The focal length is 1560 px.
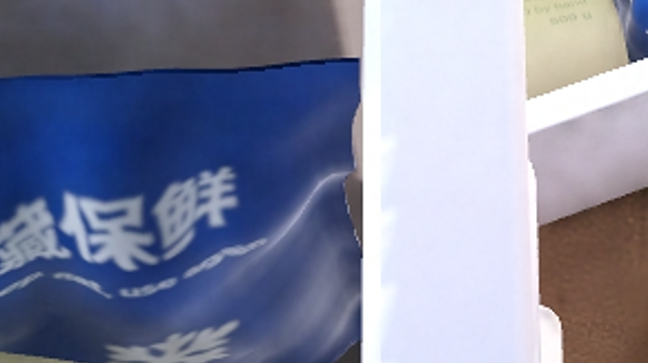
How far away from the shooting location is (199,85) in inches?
6.45

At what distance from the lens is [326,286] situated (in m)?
0.236

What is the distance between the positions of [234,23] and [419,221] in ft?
0.312

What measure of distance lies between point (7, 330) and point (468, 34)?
3.24 inches

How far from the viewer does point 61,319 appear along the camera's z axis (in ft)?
0.662

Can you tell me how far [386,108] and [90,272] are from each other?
0.179ft

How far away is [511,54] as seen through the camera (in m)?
0.143

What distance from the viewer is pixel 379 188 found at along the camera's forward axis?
0.140 m

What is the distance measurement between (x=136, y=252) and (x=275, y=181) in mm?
17

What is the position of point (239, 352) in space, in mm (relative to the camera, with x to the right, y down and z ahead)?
(-12, 24, 223)

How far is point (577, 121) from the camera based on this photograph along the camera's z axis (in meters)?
0.642

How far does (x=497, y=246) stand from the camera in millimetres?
137

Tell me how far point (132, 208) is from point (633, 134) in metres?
0.540

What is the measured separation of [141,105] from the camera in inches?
6.51

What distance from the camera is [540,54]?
697 millimetres

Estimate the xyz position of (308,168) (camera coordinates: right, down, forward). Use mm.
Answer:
(-2, -2, 179)

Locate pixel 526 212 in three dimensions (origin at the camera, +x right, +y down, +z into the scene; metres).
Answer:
(0.018, 0.003, 0.138)
